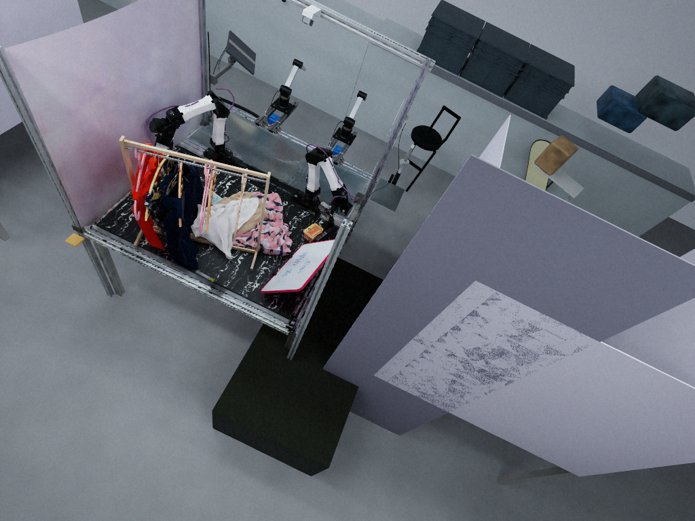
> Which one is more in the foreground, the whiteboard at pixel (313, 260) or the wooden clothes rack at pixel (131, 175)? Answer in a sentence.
The nearer one is the wooden clothes rack.
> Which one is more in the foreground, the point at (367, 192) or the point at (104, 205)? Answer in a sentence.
The nearer one is the point at (104, 205).
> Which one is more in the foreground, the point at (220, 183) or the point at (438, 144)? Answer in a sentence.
The nearer one is the point at (220, 183).
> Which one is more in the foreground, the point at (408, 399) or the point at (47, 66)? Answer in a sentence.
The nearer one is the point at (47, 66).
